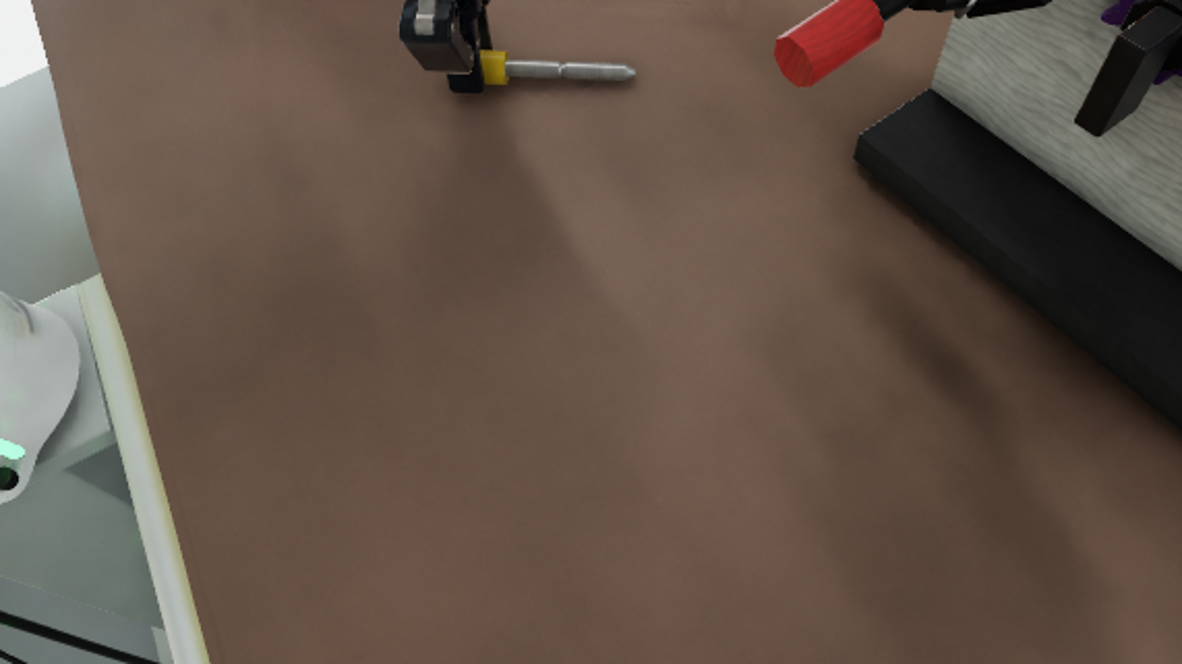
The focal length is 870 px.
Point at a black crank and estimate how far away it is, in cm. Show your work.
Position in the image: (1145, 50)
Opposite edges: (1114, 126), (1177, 0)
Size in pixels = √((1177 - 1114)² + (126 - 0)²) = 141 px
Physical size ≈ 5.1 cm
Distance = focal length · physical size / size in pixels = 870 · 5.1 / 141 = 31.5 cm
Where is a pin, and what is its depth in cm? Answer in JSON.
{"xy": [495, 61], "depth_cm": 53.5}
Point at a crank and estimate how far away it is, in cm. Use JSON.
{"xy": [829, 34], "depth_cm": 33.9}
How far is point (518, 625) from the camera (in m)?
0.390
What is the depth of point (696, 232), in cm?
47.5
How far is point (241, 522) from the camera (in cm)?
43.7
